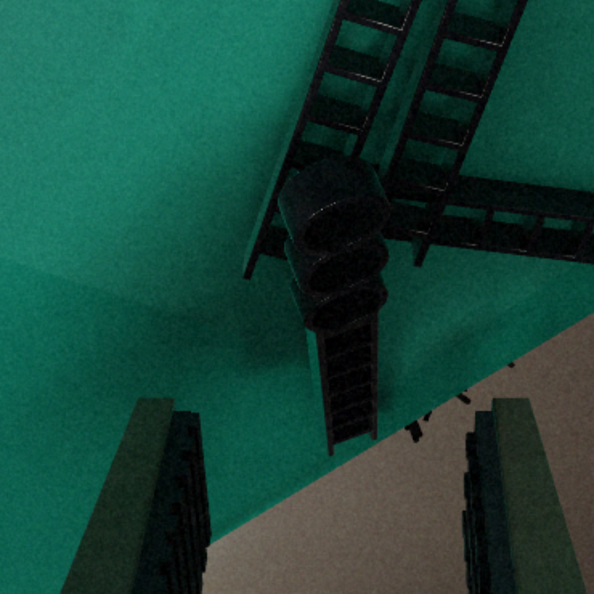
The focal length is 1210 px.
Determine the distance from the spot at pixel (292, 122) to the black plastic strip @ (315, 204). About 2.0 cm
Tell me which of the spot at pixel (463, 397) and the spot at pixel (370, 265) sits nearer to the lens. The spot at pixel (370, 265)
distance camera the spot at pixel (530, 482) About 12.6 cm
